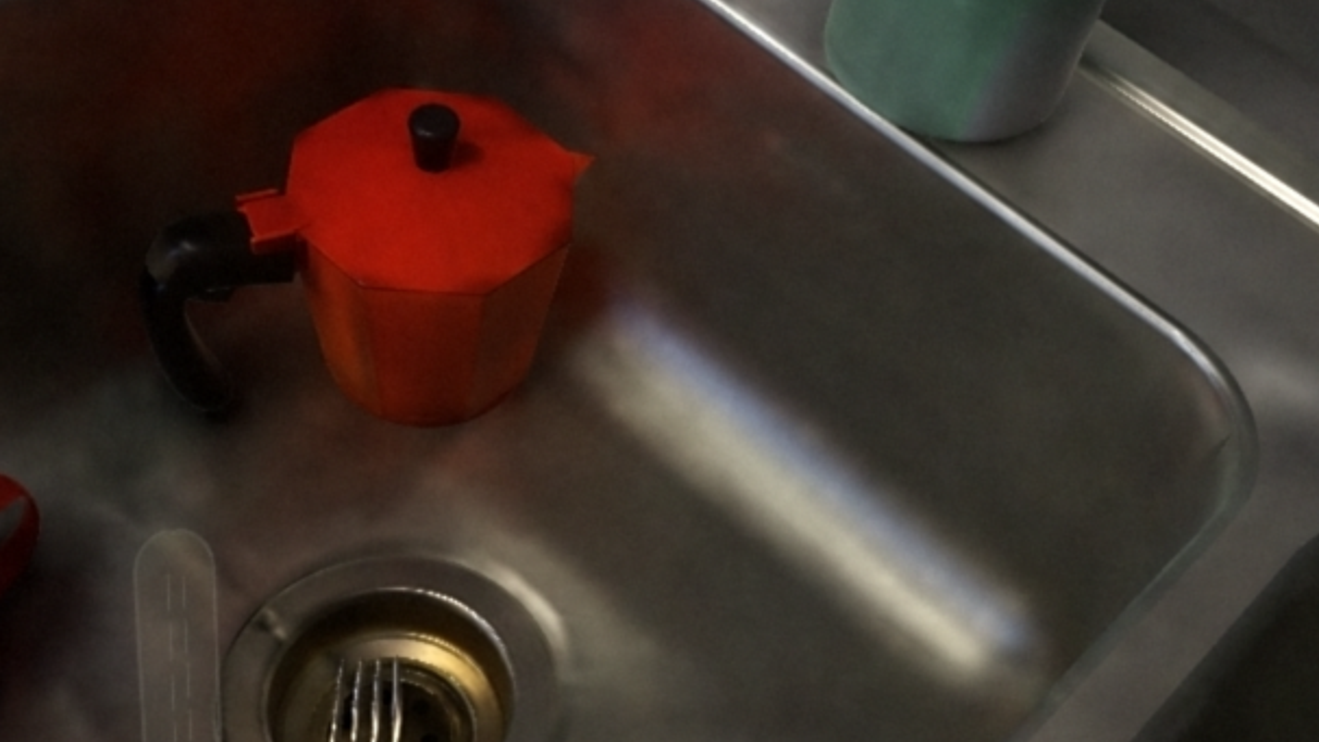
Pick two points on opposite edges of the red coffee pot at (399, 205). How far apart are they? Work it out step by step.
Actual size ~ 13.7 cm
Edges: (156, 237), (561, 270)
Apparent size = sqrt((561 - 156)**2 + (270 - 237)**2) = 406 px
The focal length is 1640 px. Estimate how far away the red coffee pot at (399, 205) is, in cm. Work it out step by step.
Distance from the camera = focal length * actual size / apparent size = 1640 * 13.7 / 406 = 55.3 cm
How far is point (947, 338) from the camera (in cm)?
54.7
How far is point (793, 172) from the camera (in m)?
0.55
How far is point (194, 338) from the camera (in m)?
0.59
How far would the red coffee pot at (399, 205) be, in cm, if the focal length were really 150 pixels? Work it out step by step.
Distance from the camera = focal length * actual size / apparent size = 150 * 13.7 / 406 = 5.1 cm
